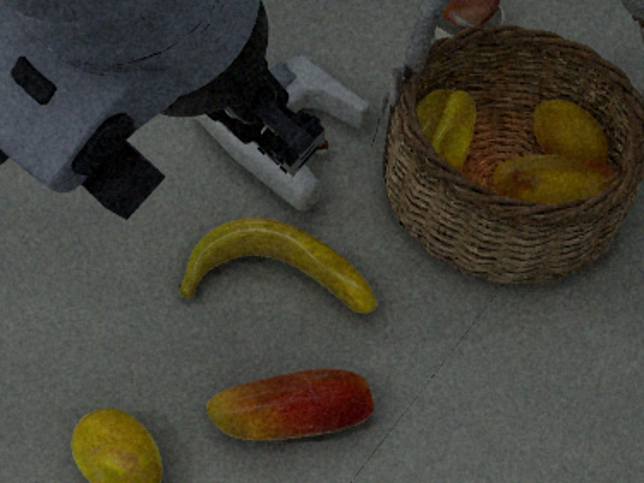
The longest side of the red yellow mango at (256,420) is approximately 117 mm.
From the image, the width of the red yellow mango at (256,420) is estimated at 46 mm.
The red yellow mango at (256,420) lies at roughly 742 mm from the camera.
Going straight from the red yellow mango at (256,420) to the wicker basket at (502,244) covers 238 mm.
